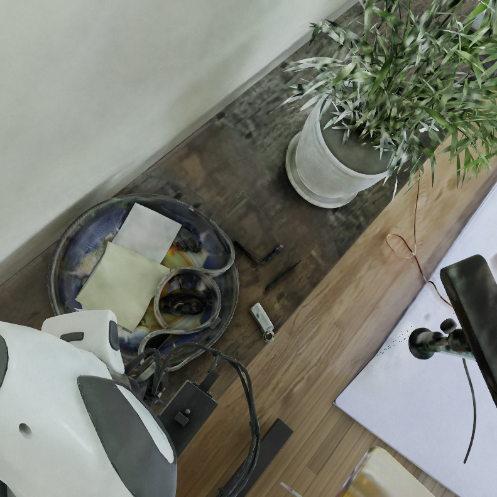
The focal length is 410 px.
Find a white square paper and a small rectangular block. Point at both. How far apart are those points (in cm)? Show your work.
White square paper: pixel (138, 236), depth ≈ 65.2 cm
Small rectangular block: pixel (261, 318), depth ≈ 70.8 cm
Difference in the image plane ≈ 23.6 cm
Depth difference = 70.8 - 65.2 = 5.6 cm
Straight-line distance = √(difference in the image plane² + depth difference²) = √(23.6² + 5.6²) = 24.3 cm
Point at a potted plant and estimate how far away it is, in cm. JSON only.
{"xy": [367, 146], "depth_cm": 67.3}
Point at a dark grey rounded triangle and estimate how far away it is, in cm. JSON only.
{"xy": [191, 243], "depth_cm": 68.4}
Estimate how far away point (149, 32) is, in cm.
42.1
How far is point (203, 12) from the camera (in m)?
0.47
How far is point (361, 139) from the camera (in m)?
0.67
